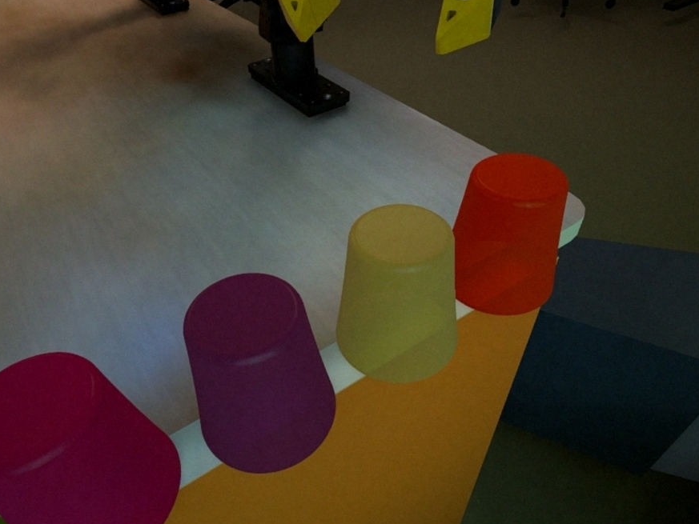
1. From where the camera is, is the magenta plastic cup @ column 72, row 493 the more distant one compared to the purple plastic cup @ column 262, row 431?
no
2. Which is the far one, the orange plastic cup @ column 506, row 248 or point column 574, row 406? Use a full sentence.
From the camera's viewpoint, the farther of the orange plastic cup @ column 506, row 248 and point column 574, row 406 is point column 574, row 406.
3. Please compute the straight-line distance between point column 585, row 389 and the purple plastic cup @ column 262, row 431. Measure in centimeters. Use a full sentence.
In the real scene, point column 585, row 389 and the purple plastic cup @ column 262, row 431 are separated by 87.7 centimeters, point to point.
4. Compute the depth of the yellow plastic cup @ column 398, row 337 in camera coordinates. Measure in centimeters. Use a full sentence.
The range from the camera to the yellow plastic cup @ column 398, row 337 is 26.5 centimeters.
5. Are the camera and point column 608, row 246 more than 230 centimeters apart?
no
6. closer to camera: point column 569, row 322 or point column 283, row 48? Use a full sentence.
Of point column 569, row 322 and point column 283, row 48, the lower depth value goes to point column 283, row 48.
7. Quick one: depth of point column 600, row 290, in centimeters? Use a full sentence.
From where the picture was taken, point column 600, row 290 is about 89.3 centimeters away.
